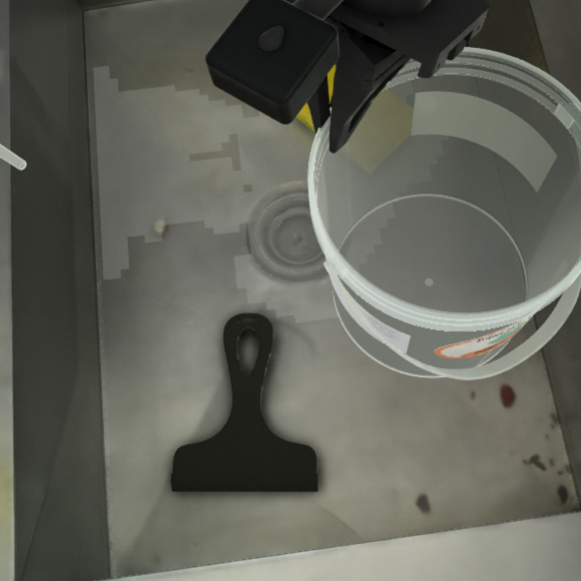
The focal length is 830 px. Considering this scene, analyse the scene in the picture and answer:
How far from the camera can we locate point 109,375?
755 millimetres

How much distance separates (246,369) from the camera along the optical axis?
756 mm

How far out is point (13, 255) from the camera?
0.59 meters

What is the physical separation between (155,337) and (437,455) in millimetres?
275

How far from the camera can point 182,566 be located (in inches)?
27.31

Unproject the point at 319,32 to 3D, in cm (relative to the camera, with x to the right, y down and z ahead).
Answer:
(1.2, -10.5, 33.9)

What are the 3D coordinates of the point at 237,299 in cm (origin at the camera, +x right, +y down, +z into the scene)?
(-5.0, 0.9, 78.2)

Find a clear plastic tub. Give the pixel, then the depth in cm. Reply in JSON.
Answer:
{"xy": [462, 269], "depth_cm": 60.8}

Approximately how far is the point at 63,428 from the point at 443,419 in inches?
12.63

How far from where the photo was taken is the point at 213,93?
2.819 feet

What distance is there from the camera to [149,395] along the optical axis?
74.9 centimetres

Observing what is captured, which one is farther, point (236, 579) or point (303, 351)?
point (303, 351)

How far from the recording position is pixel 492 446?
2.348 ft

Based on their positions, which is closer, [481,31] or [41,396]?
[41,396]

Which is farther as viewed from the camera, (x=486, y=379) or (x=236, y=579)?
(x=486, y=379)

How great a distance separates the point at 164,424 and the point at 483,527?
12.93 inches

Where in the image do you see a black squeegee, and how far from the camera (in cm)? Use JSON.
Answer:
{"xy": [199, 467], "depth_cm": 71.4}

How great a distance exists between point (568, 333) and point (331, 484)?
233 mm

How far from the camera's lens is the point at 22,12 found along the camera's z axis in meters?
0.69
